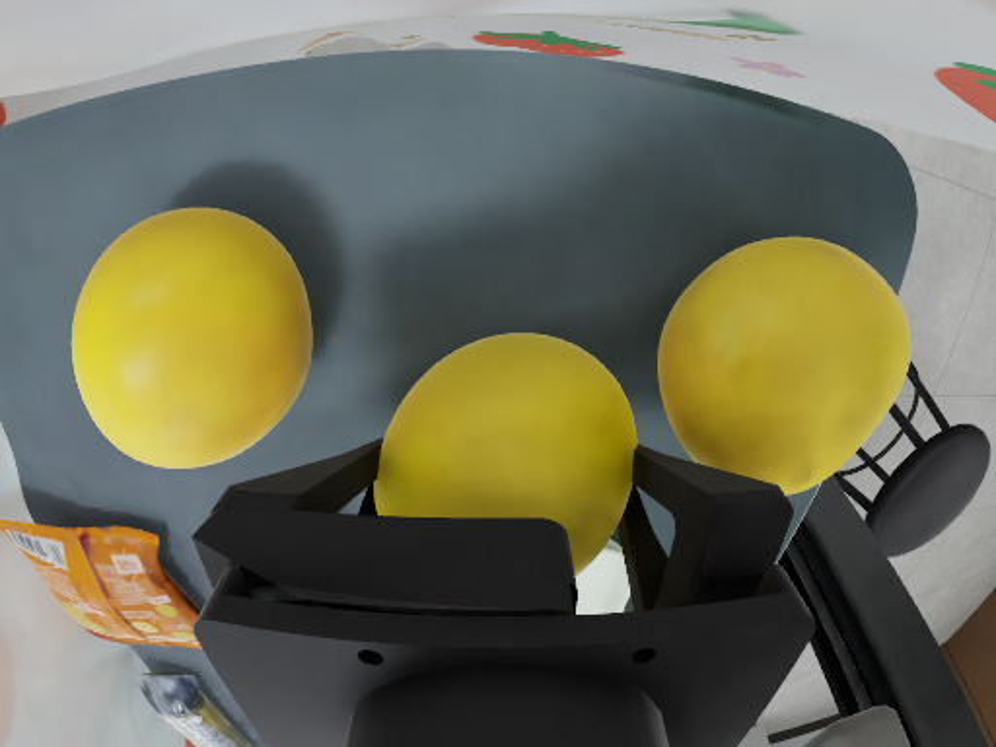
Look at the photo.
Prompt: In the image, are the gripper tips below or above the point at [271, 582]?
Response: The gripper tips appear above the point at [271, 582] in the image.

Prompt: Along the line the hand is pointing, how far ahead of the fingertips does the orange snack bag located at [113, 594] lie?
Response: 1.9 cm in the pointing direction.

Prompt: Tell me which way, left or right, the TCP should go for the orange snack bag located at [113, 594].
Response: Left, that's it.

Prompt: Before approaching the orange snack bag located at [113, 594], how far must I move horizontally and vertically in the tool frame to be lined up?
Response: The gripper should go 24.4 cm left and 13.1 cm down.

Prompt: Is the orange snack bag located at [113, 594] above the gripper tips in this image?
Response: No.

